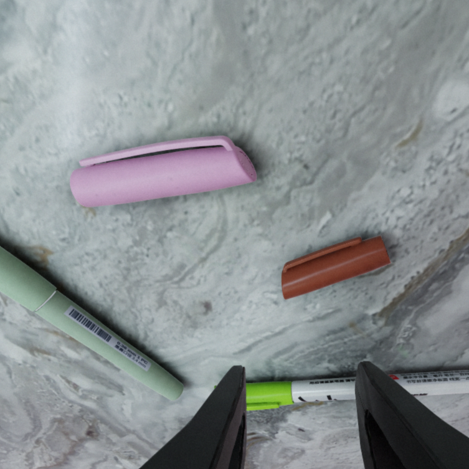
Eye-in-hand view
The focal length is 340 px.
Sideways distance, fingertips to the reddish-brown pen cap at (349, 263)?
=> 0.018 meters to the right.
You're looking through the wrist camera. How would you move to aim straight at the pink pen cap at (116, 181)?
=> 0.058 meters to the left, then 0.055 meters up.
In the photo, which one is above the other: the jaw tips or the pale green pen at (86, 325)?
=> The pale green pen at (86, 325).
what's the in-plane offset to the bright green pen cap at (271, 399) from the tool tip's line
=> 0.010 meters to the left, then 0.055 meters down.
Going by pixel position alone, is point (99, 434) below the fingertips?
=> Yes.
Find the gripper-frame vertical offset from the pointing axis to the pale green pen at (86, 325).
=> 0.012 meters down.
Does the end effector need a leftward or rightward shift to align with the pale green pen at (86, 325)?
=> Left.
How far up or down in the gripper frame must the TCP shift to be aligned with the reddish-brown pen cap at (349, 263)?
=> 0.027 meters up.
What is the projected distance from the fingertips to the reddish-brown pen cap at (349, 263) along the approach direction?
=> 0.028 meters.
